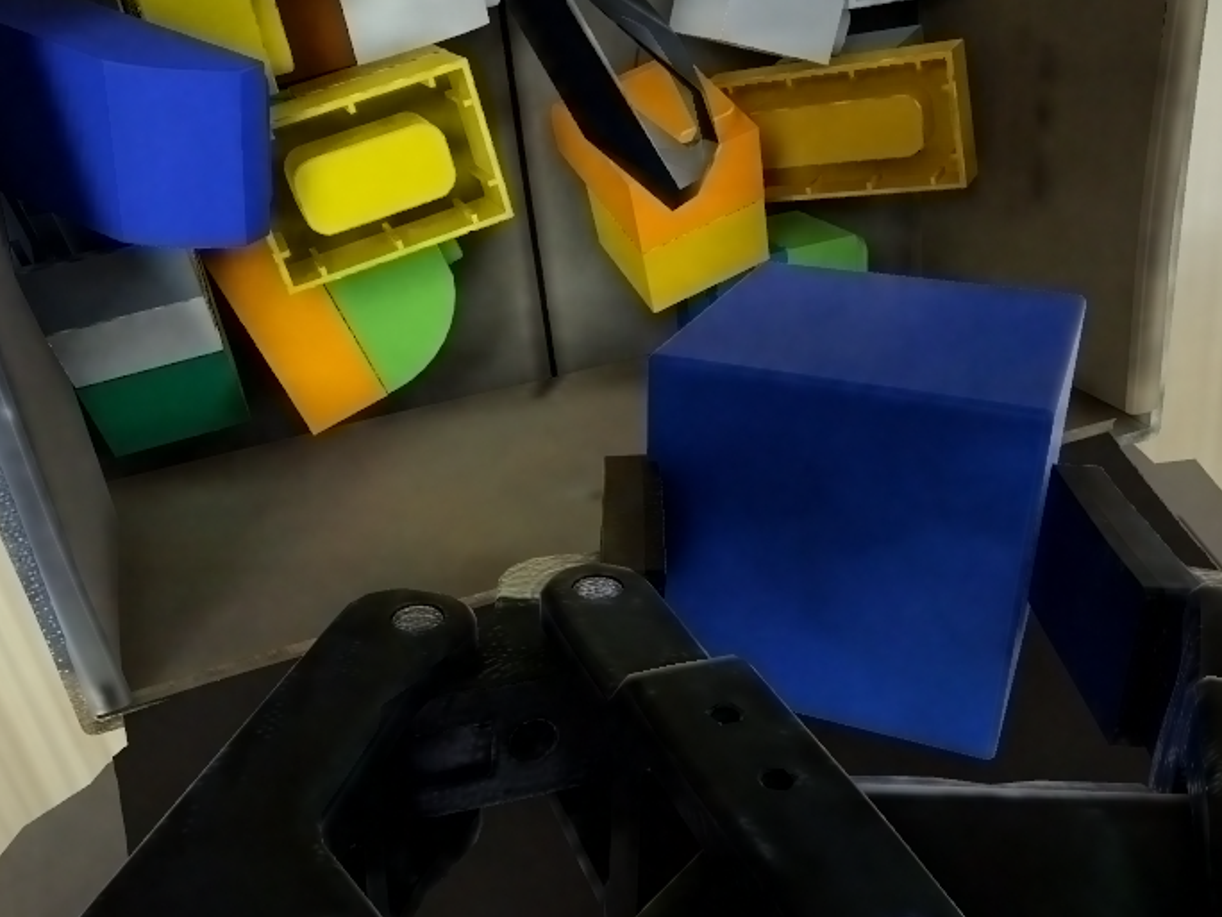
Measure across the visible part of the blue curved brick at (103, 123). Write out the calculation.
Actual span: about 3.7 cm
Edge pixels: (70, 221), (140, 18)
Apparent span = sqrt((140 - 70)^2 + (221 - 18)^2) = 215 px
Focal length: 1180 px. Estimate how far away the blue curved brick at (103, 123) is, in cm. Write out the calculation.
Distance from the camera = focal length * actual span / apparent span = 1180 * 3.7 / 215 = 20.3 cm
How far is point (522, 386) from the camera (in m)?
0.319
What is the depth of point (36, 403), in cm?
20.5
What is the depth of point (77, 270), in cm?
22.4
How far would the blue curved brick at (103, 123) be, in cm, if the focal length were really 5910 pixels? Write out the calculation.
Distance from the camera = focal length * actual span / apparent span = 5910 * 3.7 / 215 = 101.7 cm
